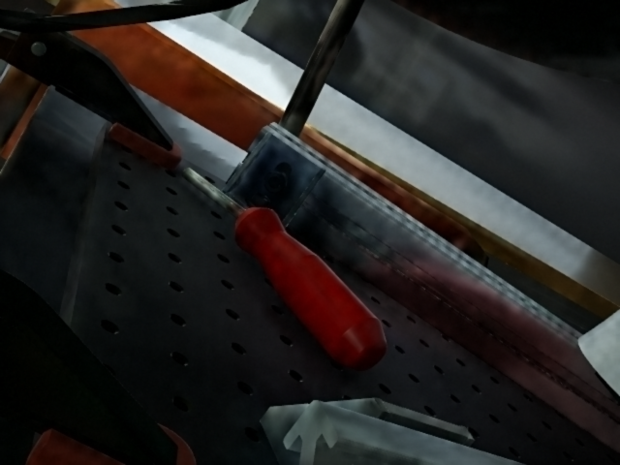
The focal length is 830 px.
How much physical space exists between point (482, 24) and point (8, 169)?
0.30 metres

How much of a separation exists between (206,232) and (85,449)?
0.20 m

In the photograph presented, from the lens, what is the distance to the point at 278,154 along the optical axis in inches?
18.05

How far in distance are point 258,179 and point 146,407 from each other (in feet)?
0.79

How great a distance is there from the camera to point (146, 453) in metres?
0.20

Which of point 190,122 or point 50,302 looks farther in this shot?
point 190,122

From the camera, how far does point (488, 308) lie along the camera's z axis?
468mm

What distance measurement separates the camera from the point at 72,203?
357mm

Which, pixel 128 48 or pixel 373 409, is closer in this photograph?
pixel 373 409

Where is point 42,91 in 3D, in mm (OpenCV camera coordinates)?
(-263, -138, 813)

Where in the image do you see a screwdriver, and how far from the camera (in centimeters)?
[290, 271], 35.7 centimeters

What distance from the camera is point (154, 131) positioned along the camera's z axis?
1.424 ft

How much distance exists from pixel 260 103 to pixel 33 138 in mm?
389

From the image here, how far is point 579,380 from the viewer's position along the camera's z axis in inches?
19.01

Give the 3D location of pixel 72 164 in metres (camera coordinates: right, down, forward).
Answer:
(-0.114, -0.033, 0.396)

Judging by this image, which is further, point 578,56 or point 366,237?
point 366,237

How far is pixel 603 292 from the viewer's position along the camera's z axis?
124.6 centimetres

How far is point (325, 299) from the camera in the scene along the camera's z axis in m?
0.34
